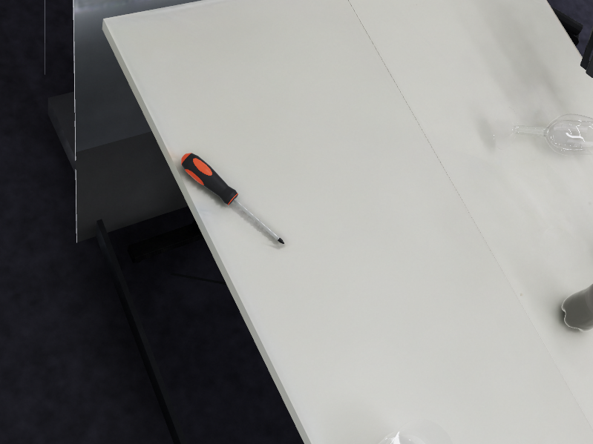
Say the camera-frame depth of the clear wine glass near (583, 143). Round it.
roughly 1.2 meters
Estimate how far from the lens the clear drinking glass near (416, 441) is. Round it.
roughly 1.0 meters
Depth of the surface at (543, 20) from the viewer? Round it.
roughly 1.4 meters
